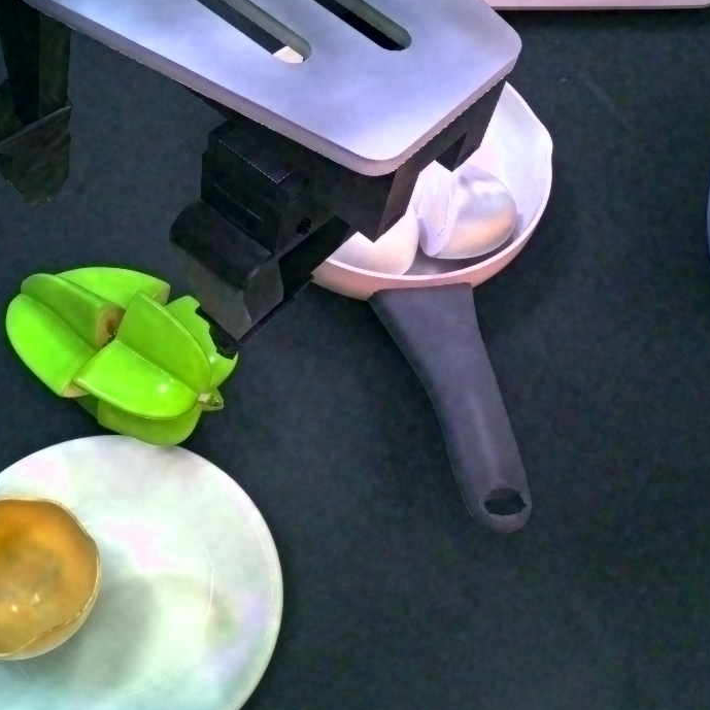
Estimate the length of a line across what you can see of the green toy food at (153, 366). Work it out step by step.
Physical size ~ 3.7 cm
Opposite edges: (114, 338), (213, 410)
Size in pixels = sqrt((213 - 114)**2 + (410 - 338)**2) = 122 px
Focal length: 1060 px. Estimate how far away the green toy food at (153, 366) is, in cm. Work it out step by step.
Distance from the camera = focal length * physical size / size in pixels = 1060 * 3.7 / 122 = 32.1 cm
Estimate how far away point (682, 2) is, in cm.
47.8
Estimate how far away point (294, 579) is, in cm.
32.6
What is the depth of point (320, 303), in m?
0.379
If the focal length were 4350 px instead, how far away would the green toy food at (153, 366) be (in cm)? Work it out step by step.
Distance from the camera = focal length * physical size / size in pixels = 4350 * 3.7 / 122 = 131.9 cm
